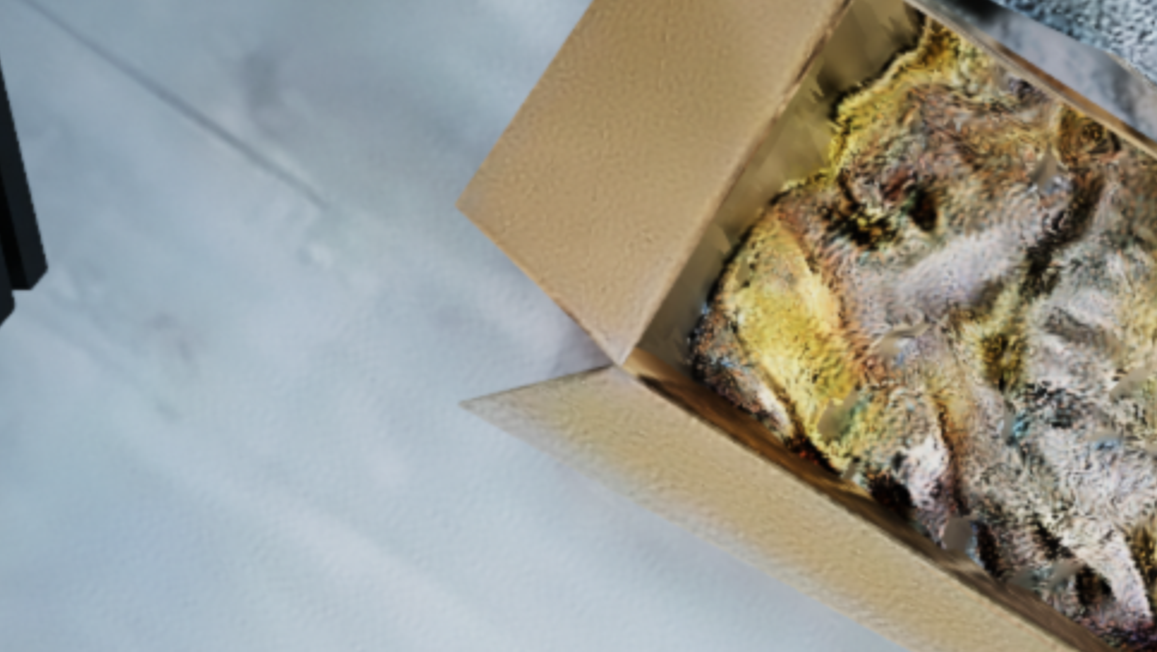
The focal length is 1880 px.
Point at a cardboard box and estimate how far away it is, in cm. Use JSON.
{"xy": [1062, 444], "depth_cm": 108.5}
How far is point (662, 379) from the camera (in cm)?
103.5
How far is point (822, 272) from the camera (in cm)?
104.5
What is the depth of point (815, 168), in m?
1.057
